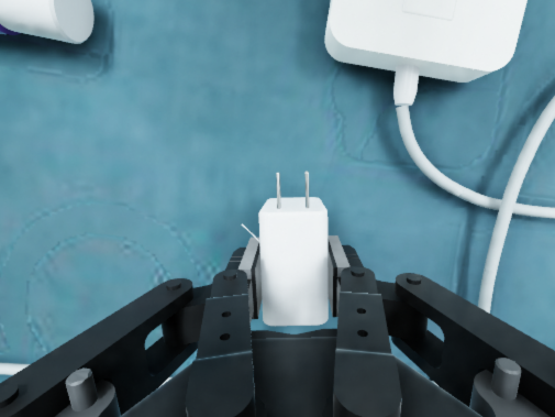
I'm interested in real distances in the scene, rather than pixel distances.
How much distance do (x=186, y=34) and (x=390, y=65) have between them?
0.115 metres

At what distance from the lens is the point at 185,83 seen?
184 millimetres

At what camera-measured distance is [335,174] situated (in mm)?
187

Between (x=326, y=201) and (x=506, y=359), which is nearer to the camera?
(x=506, y=359)

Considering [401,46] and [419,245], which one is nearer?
[401,46]

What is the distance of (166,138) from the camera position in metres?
0.189

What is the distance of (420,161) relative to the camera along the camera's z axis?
16.9cm

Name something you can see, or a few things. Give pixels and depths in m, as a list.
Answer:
- white adapter (302,302): 0.134 m
- power strip cord (425,168): 0.170 m

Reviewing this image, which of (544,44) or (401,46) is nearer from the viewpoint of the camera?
(401,46)

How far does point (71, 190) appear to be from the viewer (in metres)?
0.198

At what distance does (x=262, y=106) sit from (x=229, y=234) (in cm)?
8.0

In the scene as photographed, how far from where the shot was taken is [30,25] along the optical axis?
159 millimetres

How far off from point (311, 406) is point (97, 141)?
189mm

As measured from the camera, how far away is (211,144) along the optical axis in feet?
0.619

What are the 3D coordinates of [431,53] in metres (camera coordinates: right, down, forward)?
(0.075, -0.075, 0.146)

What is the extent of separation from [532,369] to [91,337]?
0.107m

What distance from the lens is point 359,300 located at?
0.086m

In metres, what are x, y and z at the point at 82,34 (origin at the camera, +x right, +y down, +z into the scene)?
(-0.103, -0.092, 0.172)
